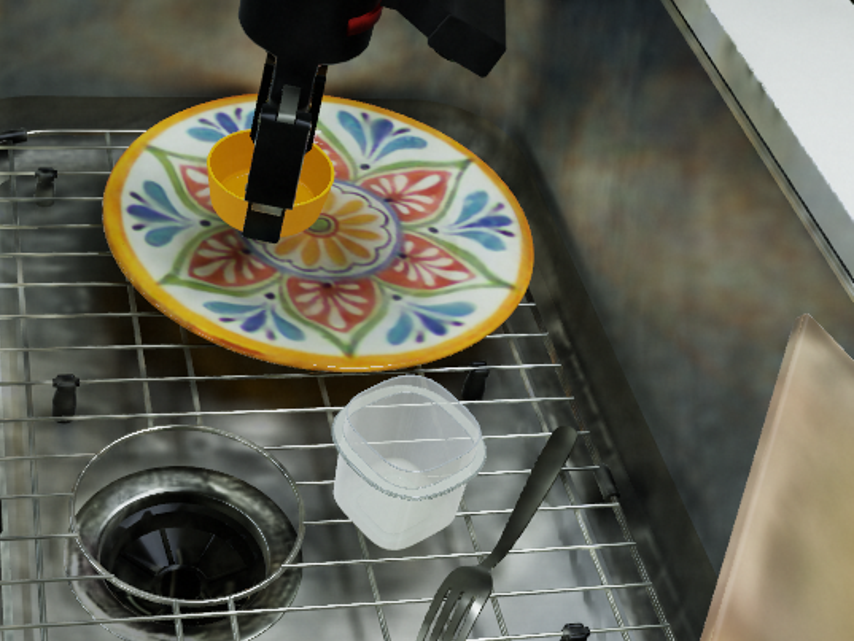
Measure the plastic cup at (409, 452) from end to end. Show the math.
Actual size ≈ 8.2 cm
Endpoints: (346, 516), (460, 402)
Apparent size = sqrt((460 - 346)^2 + (516 - 402)^2) = 161 px
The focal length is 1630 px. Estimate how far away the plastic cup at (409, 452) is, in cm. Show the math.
Depth = focal length * actual size / apparent size = 1630 * 8.2 / 161 = 83.0 cm
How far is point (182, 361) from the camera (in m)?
0.949
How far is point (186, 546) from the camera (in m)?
0.879
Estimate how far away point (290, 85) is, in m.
0.871
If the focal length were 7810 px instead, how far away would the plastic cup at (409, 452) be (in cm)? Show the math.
Depth = focal length * actual size / apparent size = 7810 * 8.2 / 161 = 397.8 cm
